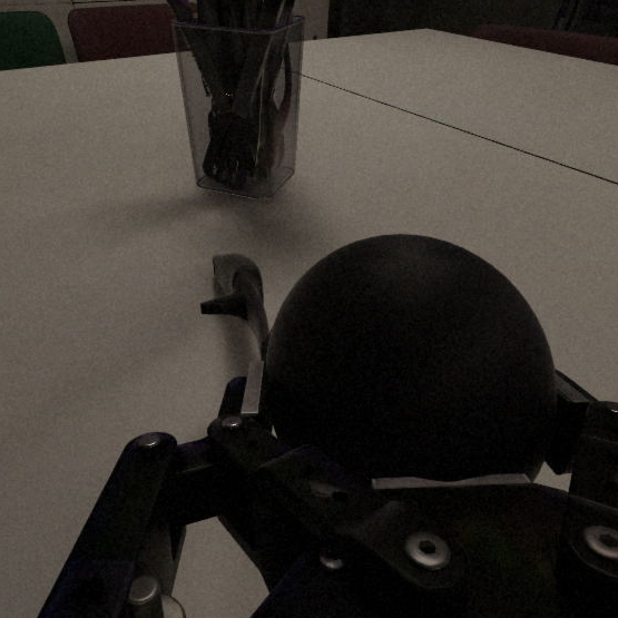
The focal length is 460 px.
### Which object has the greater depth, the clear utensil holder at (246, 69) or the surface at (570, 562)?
clear utensil holder at (246, 69)

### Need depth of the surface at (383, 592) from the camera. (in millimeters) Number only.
66

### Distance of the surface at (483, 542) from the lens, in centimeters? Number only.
7.8

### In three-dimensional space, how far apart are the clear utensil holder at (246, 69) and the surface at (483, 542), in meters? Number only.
0.437

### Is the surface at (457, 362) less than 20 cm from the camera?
yes

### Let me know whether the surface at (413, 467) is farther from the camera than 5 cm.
yes

